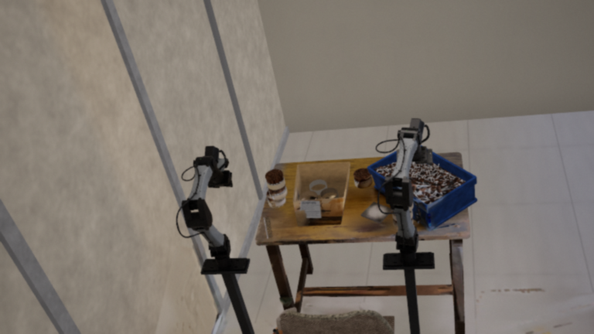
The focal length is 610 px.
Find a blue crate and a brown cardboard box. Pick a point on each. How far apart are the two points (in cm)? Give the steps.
Blue crate: at (425, 215), depth ≈ 266.9 cm
Brown cardboard box: at (315, 214), depth ≈ 280.1 cm
Difference in the image plane ≈ 47.4 cm
Depth difference = 280.1 − 266.9 = 13.2 cm
Straight-line distance = √(difference in the image plane² + depth difference²) = √(47.4² + 13.2²) = 49.2 cm
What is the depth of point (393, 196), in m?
2.284
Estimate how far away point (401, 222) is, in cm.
236.9
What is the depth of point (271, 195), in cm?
296.2
